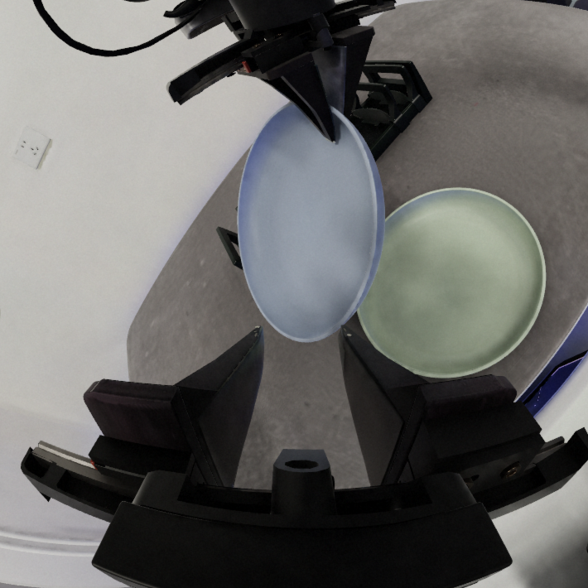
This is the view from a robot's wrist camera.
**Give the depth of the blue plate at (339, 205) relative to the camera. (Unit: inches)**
8.1

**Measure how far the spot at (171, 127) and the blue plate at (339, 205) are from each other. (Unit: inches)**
24.1

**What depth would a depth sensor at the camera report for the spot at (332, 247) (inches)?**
8.7

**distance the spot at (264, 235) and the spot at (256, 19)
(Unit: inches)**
8.6

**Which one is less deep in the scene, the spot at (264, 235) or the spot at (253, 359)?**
spot at (253, 359)

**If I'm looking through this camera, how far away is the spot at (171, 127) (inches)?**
23.2

